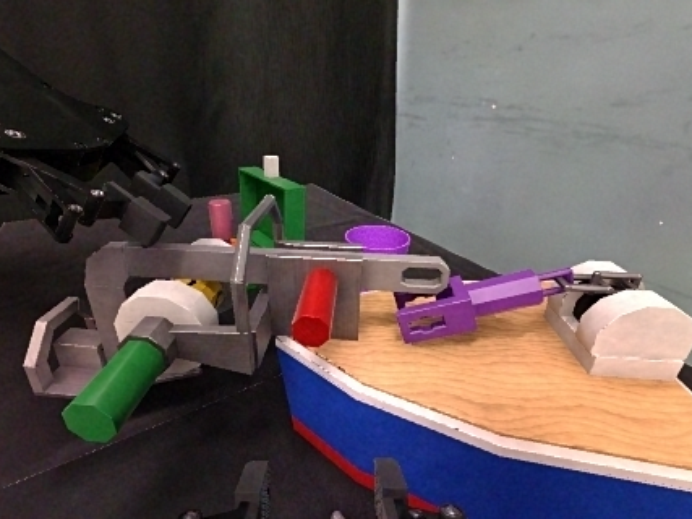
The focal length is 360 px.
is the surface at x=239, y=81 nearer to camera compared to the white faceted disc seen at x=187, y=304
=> no
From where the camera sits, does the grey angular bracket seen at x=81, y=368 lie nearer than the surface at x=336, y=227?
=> yes
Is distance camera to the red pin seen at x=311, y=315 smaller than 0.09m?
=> no
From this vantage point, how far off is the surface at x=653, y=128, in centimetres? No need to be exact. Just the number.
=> 53
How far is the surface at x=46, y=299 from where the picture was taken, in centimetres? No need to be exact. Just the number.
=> 38
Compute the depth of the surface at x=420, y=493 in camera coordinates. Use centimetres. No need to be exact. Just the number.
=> 19
